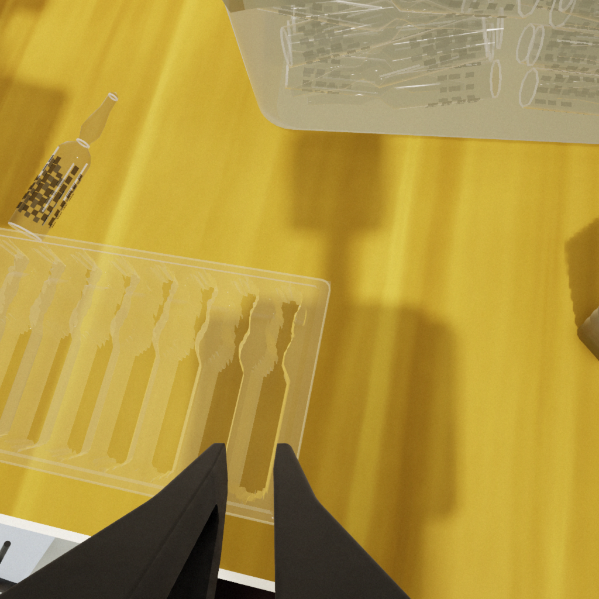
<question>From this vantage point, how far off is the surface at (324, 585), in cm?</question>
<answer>6.4 cm</answer>
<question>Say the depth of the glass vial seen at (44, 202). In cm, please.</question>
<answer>23.4 cm</answer>
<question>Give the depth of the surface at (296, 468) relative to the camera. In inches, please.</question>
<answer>4.1 in</answer>
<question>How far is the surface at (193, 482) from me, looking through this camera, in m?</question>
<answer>0.098 m</answer>
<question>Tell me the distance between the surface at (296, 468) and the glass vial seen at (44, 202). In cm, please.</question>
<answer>19.1 cm</answer>
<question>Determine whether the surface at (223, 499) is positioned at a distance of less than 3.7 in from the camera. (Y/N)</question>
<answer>N</answer>
